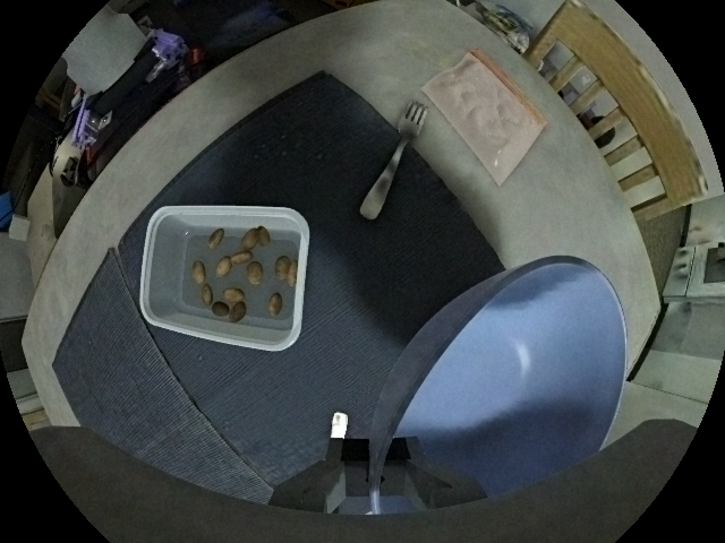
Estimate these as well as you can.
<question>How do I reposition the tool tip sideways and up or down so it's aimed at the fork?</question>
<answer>Just 9 mm to the right and 145 mm up.</answer>
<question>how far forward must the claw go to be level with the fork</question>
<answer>Close to 114 mm.</answer>
